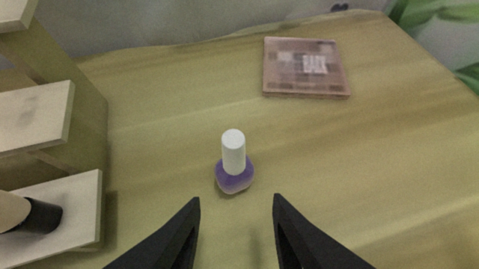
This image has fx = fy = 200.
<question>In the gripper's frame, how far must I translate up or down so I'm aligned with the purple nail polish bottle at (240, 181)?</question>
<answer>down by 0.017m</answer>
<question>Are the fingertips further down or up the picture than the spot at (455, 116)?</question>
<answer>down</answer>
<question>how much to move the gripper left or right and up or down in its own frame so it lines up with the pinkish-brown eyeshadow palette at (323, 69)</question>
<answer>right by 0.105m, then up by 0.051m</answer>
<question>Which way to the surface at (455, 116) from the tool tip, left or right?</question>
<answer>right</answer>
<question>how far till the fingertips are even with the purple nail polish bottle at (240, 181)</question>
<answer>0.041m</answer>
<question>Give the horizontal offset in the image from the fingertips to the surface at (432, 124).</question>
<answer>right by 0.211m</answer>
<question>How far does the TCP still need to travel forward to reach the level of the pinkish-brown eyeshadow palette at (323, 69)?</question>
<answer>0.172m</answer>
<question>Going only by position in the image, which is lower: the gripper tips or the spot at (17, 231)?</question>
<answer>the spot at (17, 231)</answer>
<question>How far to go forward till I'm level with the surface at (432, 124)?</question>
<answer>0.118m</answer>
